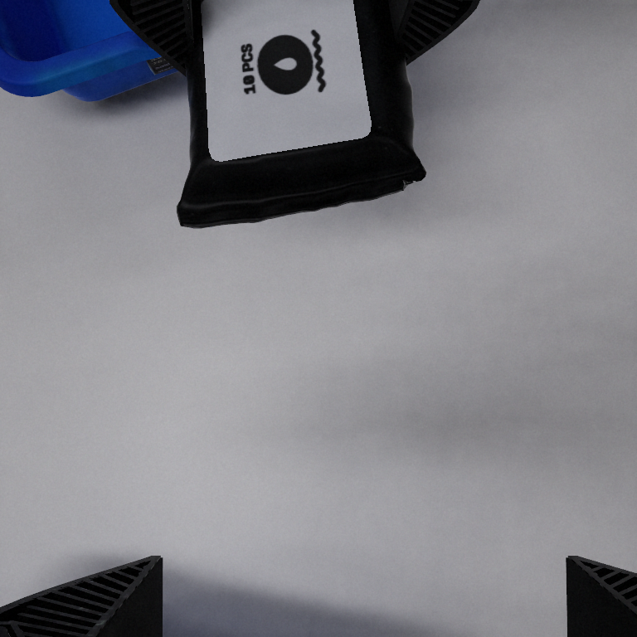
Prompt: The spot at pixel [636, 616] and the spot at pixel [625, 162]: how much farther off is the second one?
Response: 26.7 centimetres

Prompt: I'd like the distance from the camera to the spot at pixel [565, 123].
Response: 40.0 centimetres

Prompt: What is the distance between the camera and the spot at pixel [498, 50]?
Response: 40.9 centimetres

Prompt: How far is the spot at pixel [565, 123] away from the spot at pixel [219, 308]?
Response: 22.9 centimetres

